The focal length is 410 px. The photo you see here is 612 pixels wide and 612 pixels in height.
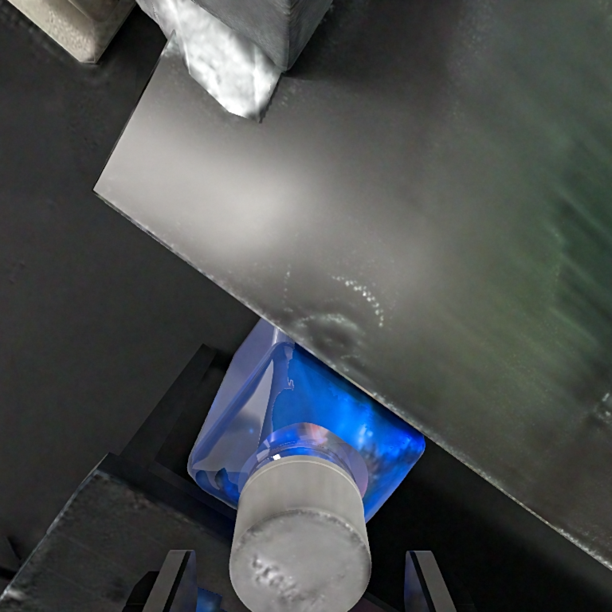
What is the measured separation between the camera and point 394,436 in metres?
0.155

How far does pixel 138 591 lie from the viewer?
0.110m

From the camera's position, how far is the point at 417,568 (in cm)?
11.3

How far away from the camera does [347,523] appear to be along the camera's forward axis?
10.8cm

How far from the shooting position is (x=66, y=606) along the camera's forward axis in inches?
6.04

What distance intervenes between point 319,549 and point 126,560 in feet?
0.280

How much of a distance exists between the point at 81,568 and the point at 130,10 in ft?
0.954

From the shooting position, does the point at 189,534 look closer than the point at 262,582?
No

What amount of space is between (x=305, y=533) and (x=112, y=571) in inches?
3.59

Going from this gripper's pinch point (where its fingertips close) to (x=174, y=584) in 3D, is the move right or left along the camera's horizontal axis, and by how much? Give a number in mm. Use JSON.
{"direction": "left", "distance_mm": 33}

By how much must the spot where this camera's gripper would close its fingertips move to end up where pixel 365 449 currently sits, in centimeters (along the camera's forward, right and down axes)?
(2.6, 2.3, -2.9)

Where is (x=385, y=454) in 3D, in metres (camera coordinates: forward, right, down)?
(0.152, 0.029, 0.055)

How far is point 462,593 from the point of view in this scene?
110mm

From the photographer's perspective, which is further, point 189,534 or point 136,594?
point 189,534

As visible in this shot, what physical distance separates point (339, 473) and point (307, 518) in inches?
0.88

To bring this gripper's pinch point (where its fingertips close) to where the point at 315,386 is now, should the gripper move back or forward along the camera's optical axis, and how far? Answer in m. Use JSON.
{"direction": "forward", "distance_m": 0.027}

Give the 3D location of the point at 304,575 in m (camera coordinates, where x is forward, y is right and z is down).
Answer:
(0.111, 0.000, 0.073)

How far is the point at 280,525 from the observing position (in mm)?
107

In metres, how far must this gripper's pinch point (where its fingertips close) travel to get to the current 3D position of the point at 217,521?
0.045

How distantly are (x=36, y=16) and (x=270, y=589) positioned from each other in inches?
12.59

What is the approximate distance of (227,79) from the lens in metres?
0.117

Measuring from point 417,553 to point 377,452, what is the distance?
0.037 m

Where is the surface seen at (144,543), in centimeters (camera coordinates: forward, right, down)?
(14.8, -5.9, 8.6)

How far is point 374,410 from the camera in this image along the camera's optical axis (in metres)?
0.156

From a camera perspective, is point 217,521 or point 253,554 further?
point 217,521
